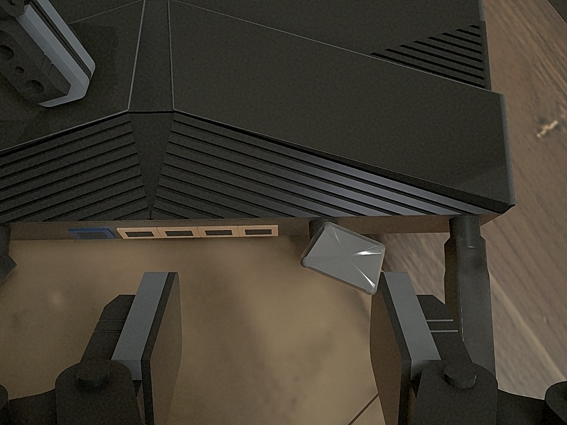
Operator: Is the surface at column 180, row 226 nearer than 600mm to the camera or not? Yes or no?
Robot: yes
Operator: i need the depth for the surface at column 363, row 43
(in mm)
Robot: Approximately 309mm.
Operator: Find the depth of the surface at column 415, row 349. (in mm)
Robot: I'd estimate 138mm.
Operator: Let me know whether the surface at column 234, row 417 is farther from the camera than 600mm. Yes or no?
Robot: no
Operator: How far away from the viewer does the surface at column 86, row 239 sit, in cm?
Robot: 30.6cm or so.
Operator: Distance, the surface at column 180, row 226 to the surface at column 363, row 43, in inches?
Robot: ~3.9in
